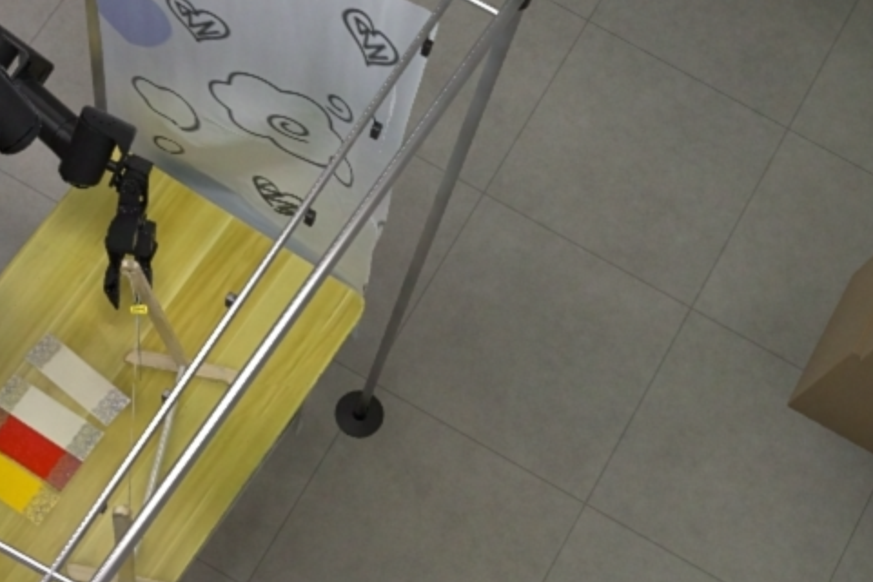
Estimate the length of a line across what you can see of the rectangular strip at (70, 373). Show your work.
True span: about 20.7 cm
Edge pixels: (36, 344), (118, 413)
Apparent span = sqrt((118 - 36)^2 + (413 - 344)^2) = 107 px
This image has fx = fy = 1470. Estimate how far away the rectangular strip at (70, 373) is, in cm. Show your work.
Distance from the camera = focal length * true span / apparent span = 1470 * 20.7 / 107 = 284.4 cm
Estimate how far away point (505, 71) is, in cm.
385.9
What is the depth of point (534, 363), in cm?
363.8
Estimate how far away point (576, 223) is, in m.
3.751
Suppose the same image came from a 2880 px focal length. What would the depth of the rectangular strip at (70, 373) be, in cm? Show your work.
Distance from the camera = focal length * true span / apparent span = 2880 * 20.7 / 107 = 557.2 cm
